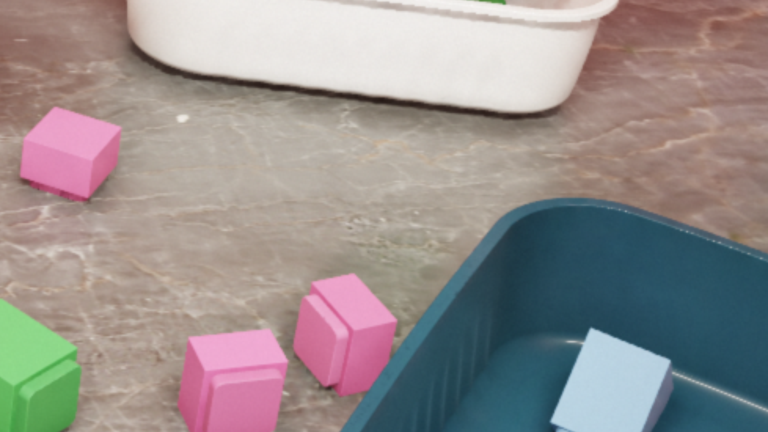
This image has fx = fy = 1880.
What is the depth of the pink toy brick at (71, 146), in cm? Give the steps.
Physical size ≈ 3.7 cm
Opposite edges: (57, 194), (82, 114)
Size in pixels = sqrt((82 - 57)^2 + (194 - 114)^2) = 84 px
Distance from the camera = focal length * physical size / size in pixels = 1880 * 3.7 / 84 = 82.8 cm
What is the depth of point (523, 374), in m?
0.734
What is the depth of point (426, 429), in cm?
66.8
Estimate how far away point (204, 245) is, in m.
0.783
